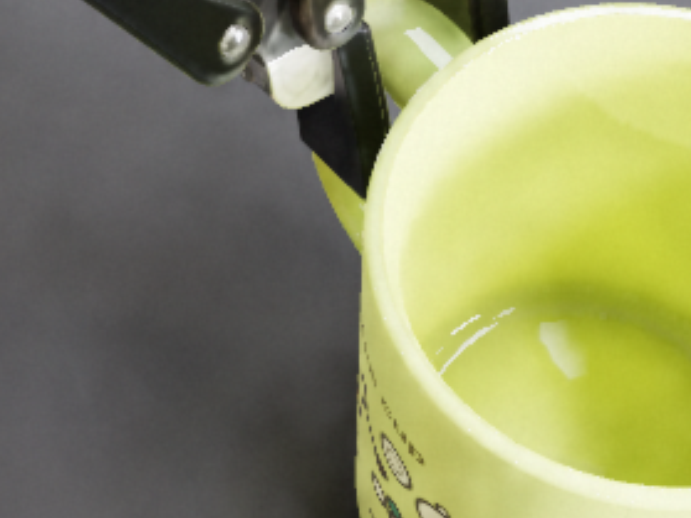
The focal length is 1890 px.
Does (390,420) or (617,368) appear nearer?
(390,420)

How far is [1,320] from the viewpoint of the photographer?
0.390 metres

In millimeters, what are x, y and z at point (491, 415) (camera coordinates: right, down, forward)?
(28, 30, 360)

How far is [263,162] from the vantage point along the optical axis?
1.352ft

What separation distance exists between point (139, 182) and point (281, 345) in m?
0.052

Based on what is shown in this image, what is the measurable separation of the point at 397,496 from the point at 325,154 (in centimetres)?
6.2

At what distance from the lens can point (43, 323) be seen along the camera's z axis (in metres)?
0.389

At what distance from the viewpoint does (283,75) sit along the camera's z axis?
0.978 ft

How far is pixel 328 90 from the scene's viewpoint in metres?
0.306

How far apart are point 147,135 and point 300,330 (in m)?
0.062

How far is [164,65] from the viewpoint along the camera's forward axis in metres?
0.428

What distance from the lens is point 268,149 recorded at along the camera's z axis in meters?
0.414

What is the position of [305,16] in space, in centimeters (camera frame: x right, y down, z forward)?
(-0.6, -3.7, 28.7)

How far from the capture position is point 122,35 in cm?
43.3

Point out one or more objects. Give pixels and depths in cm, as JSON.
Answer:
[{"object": "yellow green mug", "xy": [563, 298], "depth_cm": 37.2}]

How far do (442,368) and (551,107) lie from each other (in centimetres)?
7.0
